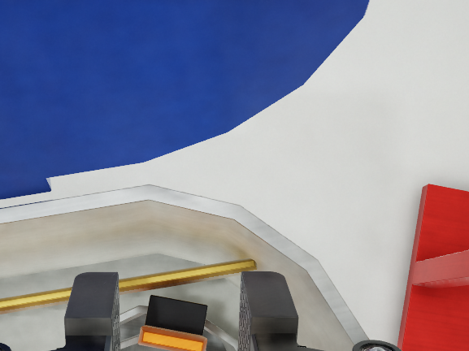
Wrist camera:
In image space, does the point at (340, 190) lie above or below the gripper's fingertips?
Above.
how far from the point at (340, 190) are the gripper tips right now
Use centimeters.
Around 14.0 centimetres.
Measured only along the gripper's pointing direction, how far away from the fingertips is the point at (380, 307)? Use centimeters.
Around 10.5 centimetres.
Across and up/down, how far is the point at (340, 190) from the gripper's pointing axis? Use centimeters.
6.0 centimetres right / 1.6 centimetres down.
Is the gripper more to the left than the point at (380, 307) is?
Yep.
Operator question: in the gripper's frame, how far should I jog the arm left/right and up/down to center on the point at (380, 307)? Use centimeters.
7.3 centimetres right / 5.2 centimetres down.
